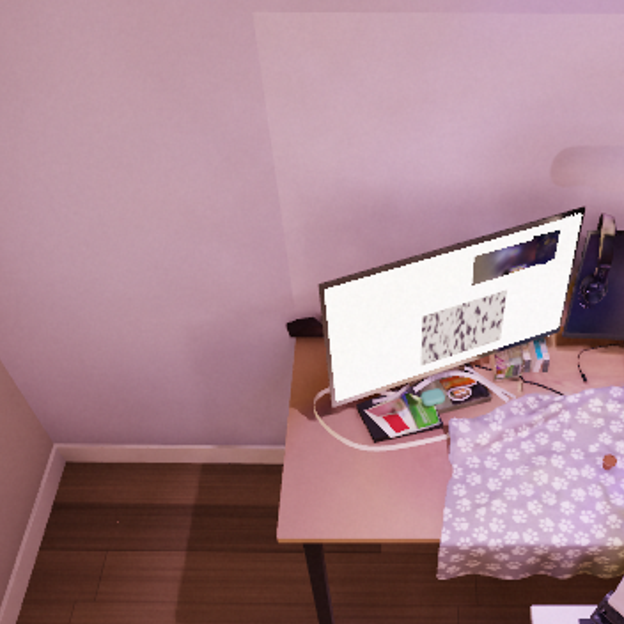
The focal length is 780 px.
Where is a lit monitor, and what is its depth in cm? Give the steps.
Location: (475, 284)
Edge pixels: (324, 346), (572, 274)
Span in the image = √((572 − 324)² + (346 − 274)²) = 258 px
Physical span ≈ 61.5 cm
Depth = focal length × physical span / span in the image = 780 × 61.5 / 258 = 185.9 cm
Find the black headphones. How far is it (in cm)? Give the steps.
Location: (591, 286)
Edge pixels: (590, 302), (613, 218)
Span in the image = √((613 − 590)² + (302 − 218)²) = 87 px
Physical span ≈ 20.8 cm
Depth = focal length × physical span / span in the image = 780 × 20.8 / 87 = 186.5 cm
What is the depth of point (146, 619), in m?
2.398
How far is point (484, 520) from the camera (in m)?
1.786
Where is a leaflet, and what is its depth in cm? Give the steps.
Location: (385, 415)
Edge pixels: (376, 422), (430, 406)
Span in the image = √((430 − 376)² + (422 − 406)²) = 56 px
Physical span ≈ 14.5 cm
Depth = focal length × physical span / span in the image = 780 × 14.5 / 56 = 202.0 cm
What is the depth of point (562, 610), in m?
1.647
